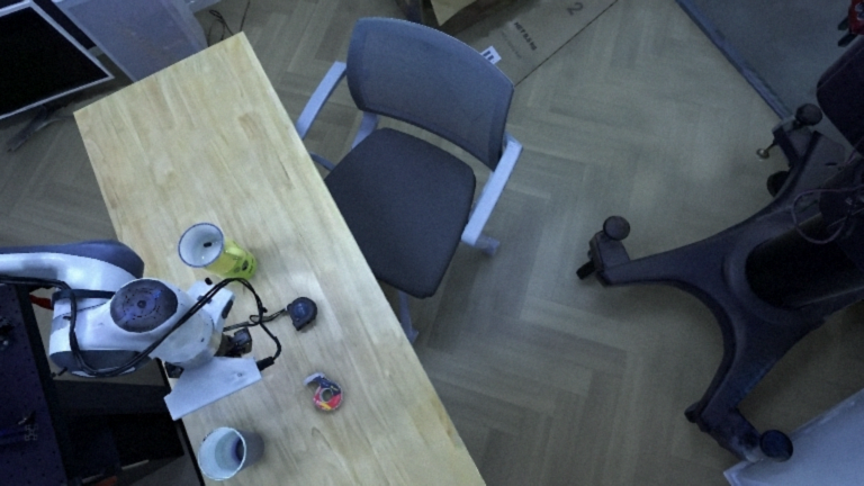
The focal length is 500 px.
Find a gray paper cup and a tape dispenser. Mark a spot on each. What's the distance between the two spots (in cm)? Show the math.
Gray paper cup: pixel (227, 447), depth ≈ 103.9 cm
Tape dispenser: pixel (336, 398), depth ≈ 107.7 cm
Difference across the image ≈ 23.5 cm
Depth difference = 107.7 − 103.9 = 3.8 cm
Distance = √(difference across the image² + depth difference²) = √(23.5² + 3.8²) = 23.8 cm
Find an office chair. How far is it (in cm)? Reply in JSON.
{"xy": [388, 217], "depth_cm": 145.9}
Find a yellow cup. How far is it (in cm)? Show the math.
Pixel: (215, 262)
Opposite edges: (185, 231), (229, 271)
Size in pixels = √((229 − 185)² + (271 − 231)²) = 59 px
Actual size ≈ 12.0 cm
Depth = focal length × actual size ÷ size in pixels = 500 × 12.0 ÷ 59 = 101.7 cm
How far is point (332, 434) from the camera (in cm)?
107.2
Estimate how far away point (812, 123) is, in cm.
164.4
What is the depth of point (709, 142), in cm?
196.0
